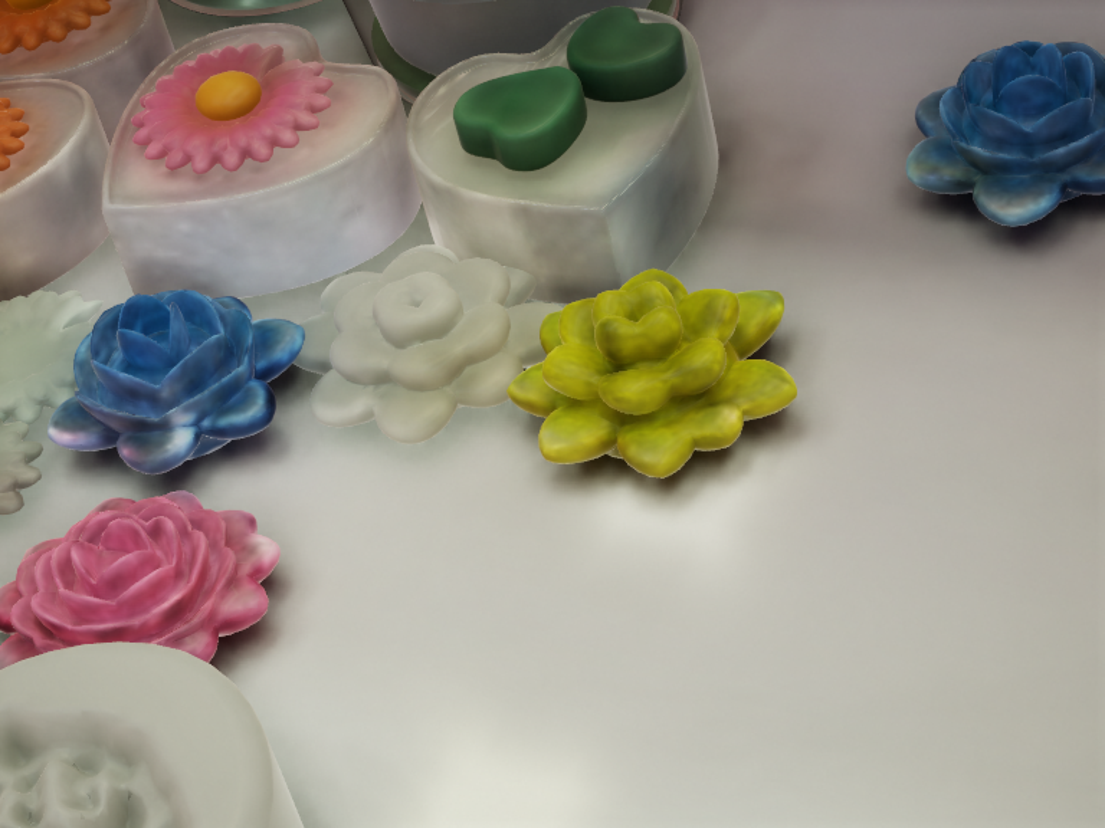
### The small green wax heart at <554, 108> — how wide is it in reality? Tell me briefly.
1.8 cm

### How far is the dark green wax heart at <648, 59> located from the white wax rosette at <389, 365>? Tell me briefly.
~5.6 cm

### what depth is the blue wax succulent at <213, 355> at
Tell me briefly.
36.2 cm.

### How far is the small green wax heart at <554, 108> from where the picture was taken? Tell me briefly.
It's roughly 36.8 cm from the lens.

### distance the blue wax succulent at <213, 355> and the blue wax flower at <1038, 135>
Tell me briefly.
About 11.4 cm apart.

